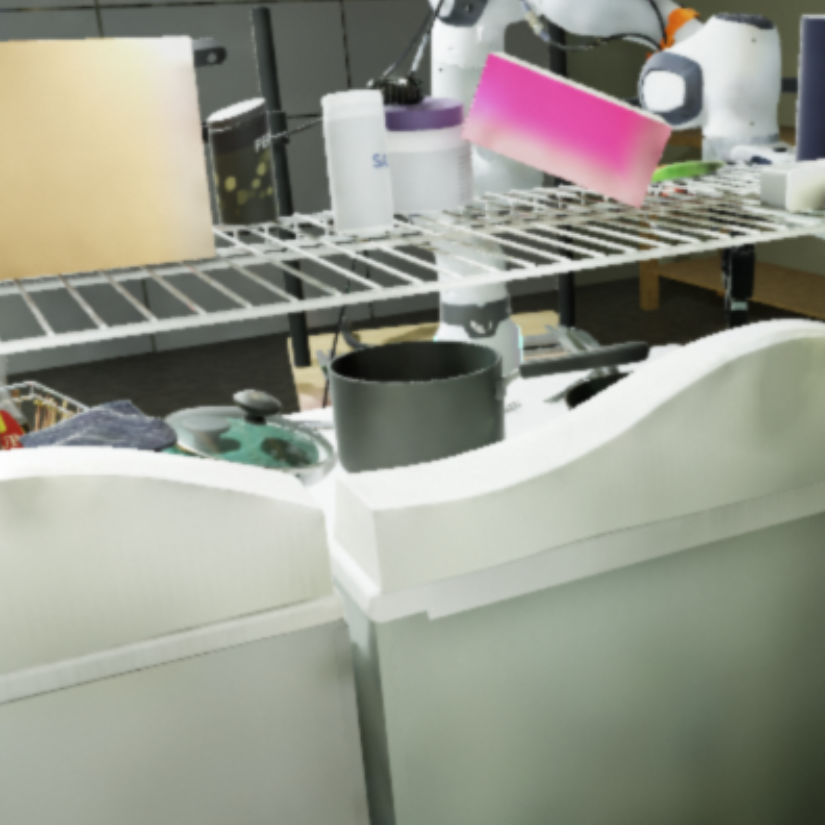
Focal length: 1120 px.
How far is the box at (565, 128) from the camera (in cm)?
83.9
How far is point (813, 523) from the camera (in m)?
1.16
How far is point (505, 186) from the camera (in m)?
1.78
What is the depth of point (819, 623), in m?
1.20
